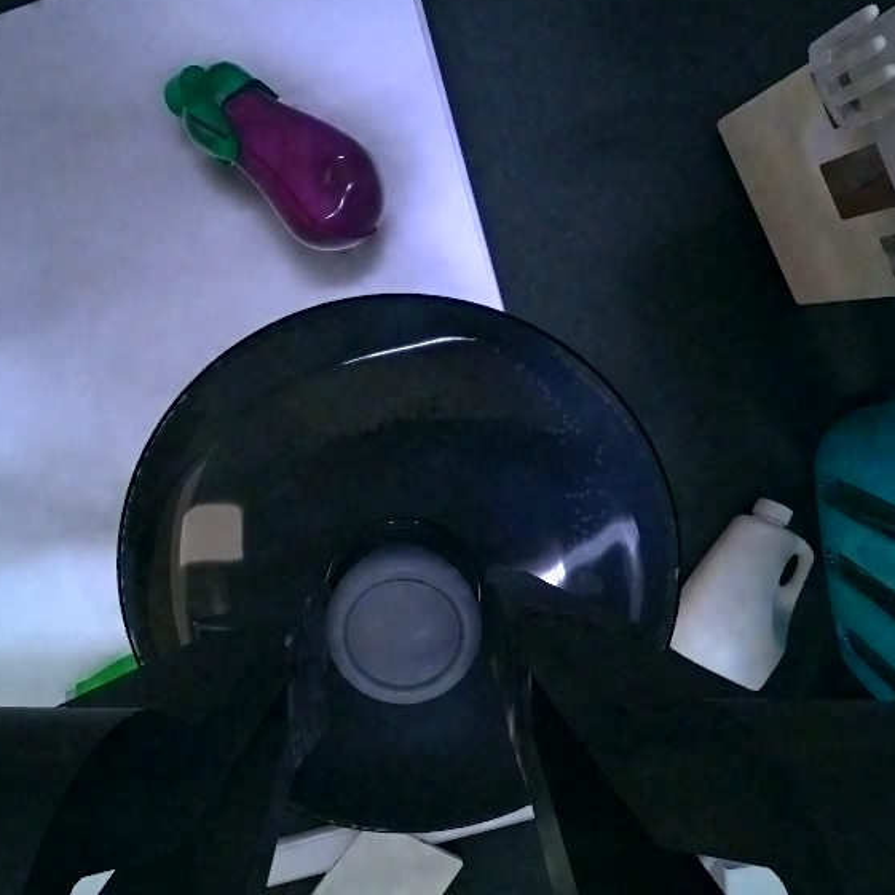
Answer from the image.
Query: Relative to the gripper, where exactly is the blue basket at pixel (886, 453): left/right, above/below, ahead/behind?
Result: Right: 0.155 m, up: 0.016 m, forward: 0.077 m
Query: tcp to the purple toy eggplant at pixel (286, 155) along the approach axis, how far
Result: 0.085 m
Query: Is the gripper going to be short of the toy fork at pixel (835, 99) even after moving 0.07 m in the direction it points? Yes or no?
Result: No
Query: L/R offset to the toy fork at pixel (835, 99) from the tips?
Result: Right: 0.099 m
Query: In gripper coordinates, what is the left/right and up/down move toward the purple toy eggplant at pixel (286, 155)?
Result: Left: 0.036 m, up: 0.108 m
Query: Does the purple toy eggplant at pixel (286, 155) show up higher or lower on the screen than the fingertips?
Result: Higher
